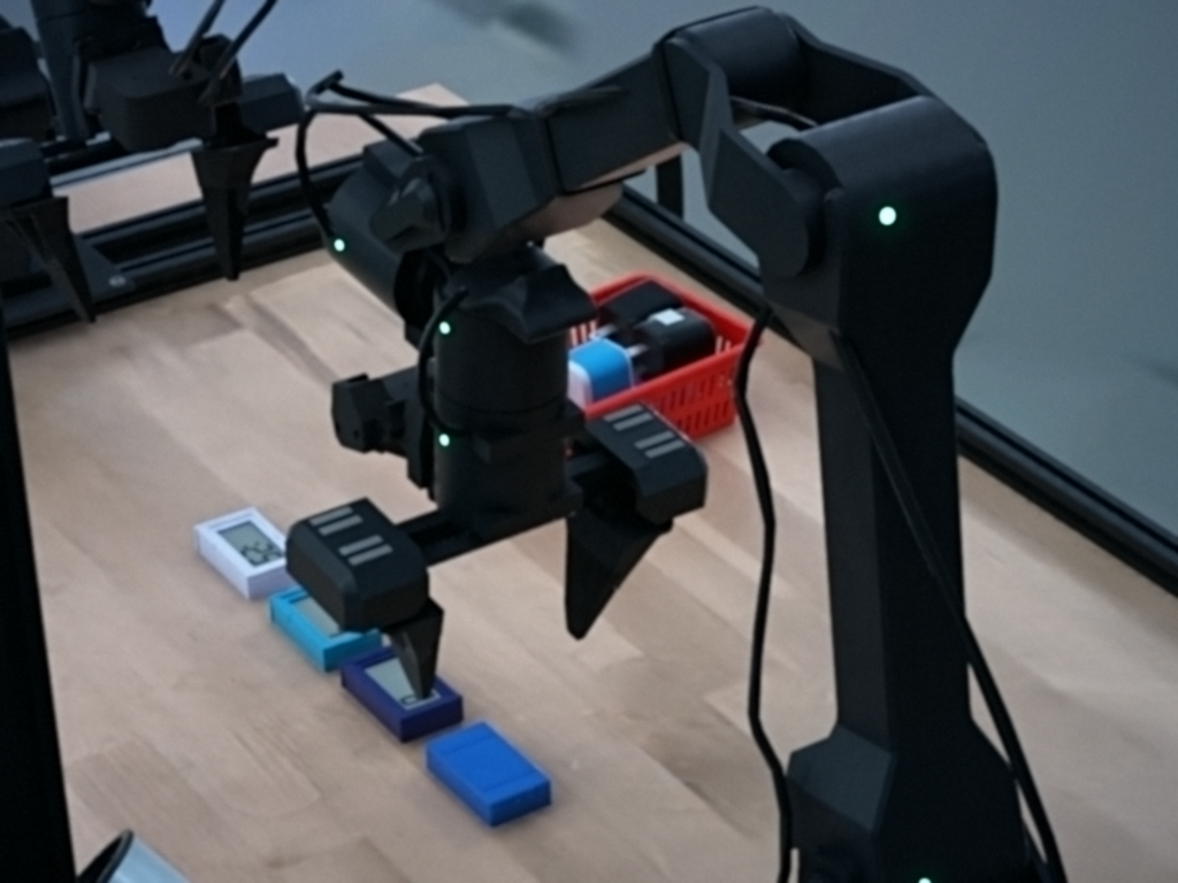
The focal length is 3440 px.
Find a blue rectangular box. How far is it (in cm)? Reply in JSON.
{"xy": [502, 774], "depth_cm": 158.9}
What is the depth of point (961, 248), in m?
1.19
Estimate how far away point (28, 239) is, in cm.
176.8
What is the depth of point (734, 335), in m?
1.89
